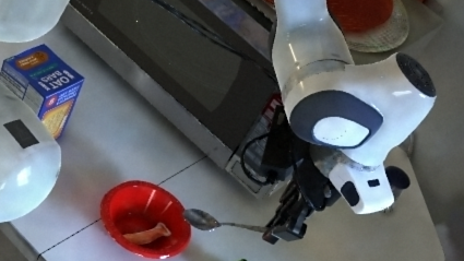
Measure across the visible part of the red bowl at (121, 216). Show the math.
Real span ≈ 15.0 cm
Edge pixels: (102, 197), (189, 241)
Apparent span = sqrt((189 - 102)^2 + (241 - 197)^2) = 97 px
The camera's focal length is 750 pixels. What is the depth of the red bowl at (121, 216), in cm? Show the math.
Distance from the camera = focal length * real span / apparent span = 750 * 15.0 / 97 = 116.0 cm
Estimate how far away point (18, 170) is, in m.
0.62
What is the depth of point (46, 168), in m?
0.64
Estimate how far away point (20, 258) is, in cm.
195.5
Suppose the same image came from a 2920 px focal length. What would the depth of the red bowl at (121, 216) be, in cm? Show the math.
Distance from the camera = focal length * real span / apparent span = 2920 * 15.0 / 97 = 451.5 cm
